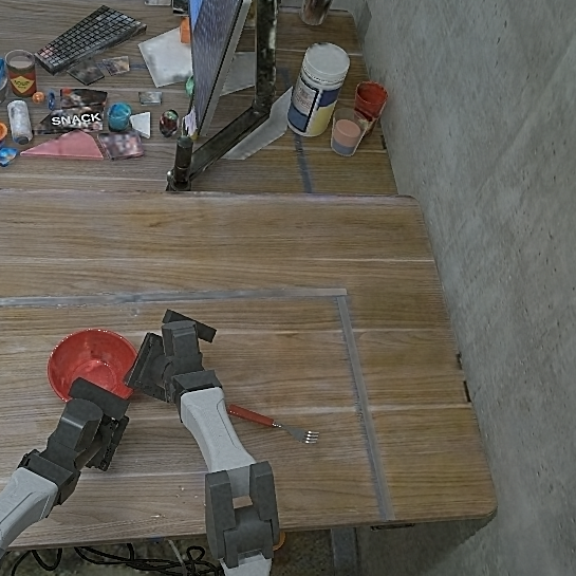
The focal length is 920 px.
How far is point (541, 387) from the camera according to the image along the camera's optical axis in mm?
1558

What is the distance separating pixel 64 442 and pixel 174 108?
3.666 ft

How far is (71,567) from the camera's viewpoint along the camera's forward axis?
236.7cm

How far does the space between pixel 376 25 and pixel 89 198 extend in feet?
3.132

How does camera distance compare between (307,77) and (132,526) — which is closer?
(132,526)

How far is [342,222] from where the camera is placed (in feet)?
6.562

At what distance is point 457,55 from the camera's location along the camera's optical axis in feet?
6.280

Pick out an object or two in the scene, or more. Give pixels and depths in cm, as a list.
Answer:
- soup tin [20, 70]: 210.1 cm
- mottled square block [114, 143]: 213.2 cm
- white lidded container [322, 96]: 217.1 cm
- keyboard [59, 51]: 224.6 cm

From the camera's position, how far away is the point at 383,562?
2.300 metres

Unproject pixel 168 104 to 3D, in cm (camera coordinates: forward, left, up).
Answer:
(225.1, 29.1, 44.8)

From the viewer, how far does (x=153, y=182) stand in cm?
211.1

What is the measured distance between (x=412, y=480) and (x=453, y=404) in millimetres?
190

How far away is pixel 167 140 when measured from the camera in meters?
2.188

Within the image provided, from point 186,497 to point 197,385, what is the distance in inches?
11.11

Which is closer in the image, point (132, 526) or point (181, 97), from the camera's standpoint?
point (132, 526)

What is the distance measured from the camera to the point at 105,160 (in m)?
2.119

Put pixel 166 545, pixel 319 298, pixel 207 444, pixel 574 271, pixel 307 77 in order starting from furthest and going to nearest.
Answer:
pixel 166 545 → pixel 307 77 → pixel 319 298 → pixel 574 271 → pixel 207 444

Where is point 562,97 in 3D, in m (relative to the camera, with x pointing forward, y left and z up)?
(1.507, -0.448, 0.310)
